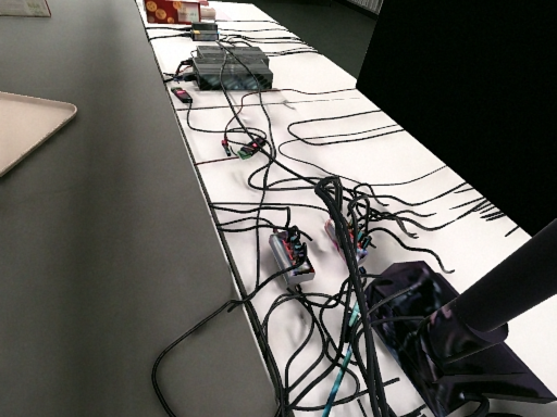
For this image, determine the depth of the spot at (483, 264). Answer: Approx. 53.8 centimeters.
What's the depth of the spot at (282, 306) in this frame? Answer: Approx. 42.2 centimeters.
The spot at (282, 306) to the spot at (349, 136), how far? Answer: Approx. 54.4 centimeters.
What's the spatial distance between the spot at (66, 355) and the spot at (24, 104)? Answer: Approx. 60.0 centimeters.
